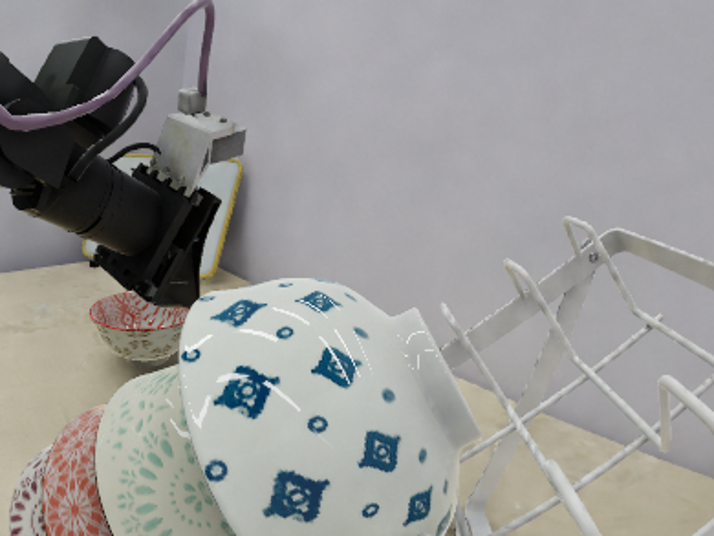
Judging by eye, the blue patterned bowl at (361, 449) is 3.8 in from the camera.
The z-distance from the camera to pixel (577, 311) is 8.9 in.
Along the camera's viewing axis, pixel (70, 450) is 5.0 in out.
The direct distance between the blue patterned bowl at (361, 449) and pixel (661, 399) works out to 3.1 in.
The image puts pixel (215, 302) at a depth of 5.0 in.
